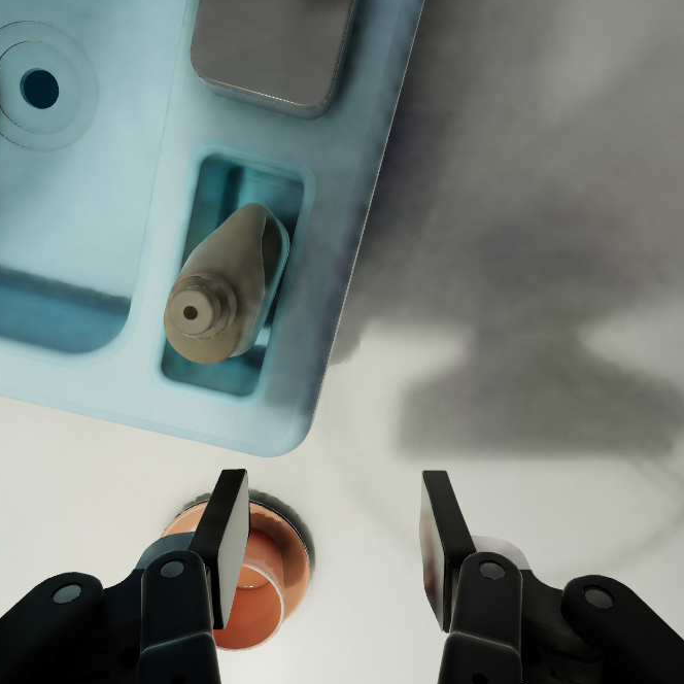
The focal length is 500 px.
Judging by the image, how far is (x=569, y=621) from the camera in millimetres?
96

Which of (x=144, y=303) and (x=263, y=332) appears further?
(x=263, y=332)

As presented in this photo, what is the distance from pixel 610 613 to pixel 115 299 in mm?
240

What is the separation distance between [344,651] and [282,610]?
0.324 ft

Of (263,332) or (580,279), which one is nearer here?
(263,332)

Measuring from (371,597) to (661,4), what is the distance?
0.39m

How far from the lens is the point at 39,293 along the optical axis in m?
0.25

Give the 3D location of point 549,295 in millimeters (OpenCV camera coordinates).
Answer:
(122, -28, 293)

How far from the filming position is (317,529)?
331mm

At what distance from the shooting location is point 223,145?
7.14 inches

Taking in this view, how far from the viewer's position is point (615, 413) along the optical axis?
12.23 inches

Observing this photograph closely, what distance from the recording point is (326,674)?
35.8cm

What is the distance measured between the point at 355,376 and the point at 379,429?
0.122ft

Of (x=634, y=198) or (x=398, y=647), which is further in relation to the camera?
(x=398, y=647)

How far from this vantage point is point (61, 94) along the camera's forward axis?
0.23 metres

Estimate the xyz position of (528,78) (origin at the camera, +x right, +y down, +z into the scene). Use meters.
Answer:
(0.101, -0.142, 0.265)

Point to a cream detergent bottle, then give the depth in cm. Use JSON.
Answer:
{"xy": [218, 271], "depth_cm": 15.5}

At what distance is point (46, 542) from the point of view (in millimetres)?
334
